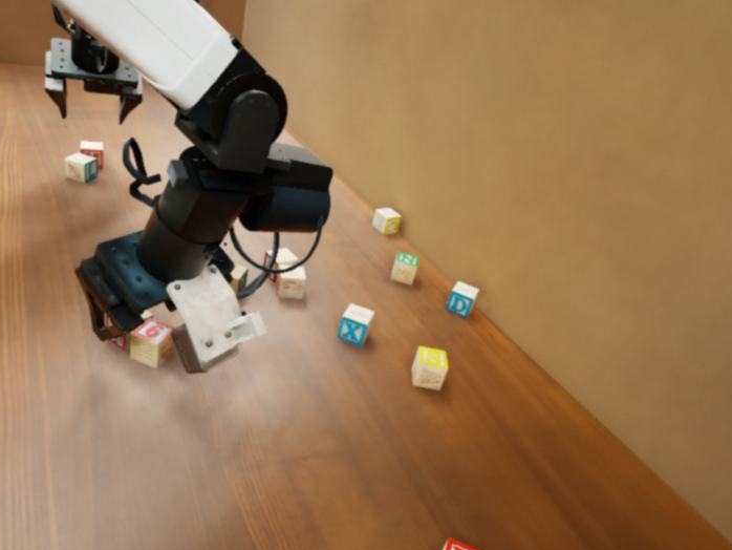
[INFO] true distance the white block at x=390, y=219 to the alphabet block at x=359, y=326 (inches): 11.5
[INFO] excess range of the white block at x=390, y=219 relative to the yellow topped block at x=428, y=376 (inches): 11.3
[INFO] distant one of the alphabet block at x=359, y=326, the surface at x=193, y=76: alphabet block at x=359, y=326
